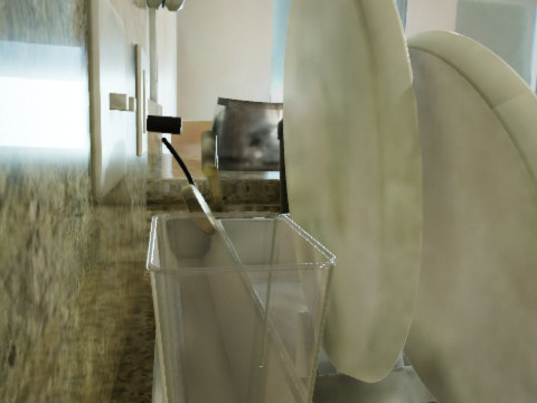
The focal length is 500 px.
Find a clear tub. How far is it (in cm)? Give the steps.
Pixel: (232, 286)
Edges: (154, 307), (327, 307)
Span in the image = 327 − 154 = 173 px
True span ≈ 4.6 cm
Depth = focal length × true span ÷ span in the image = 500 × 4.6 ÷ 173 = 13.3 cm
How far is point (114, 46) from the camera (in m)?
0.317
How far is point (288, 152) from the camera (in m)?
0.416
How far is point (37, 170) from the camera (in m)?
0.175
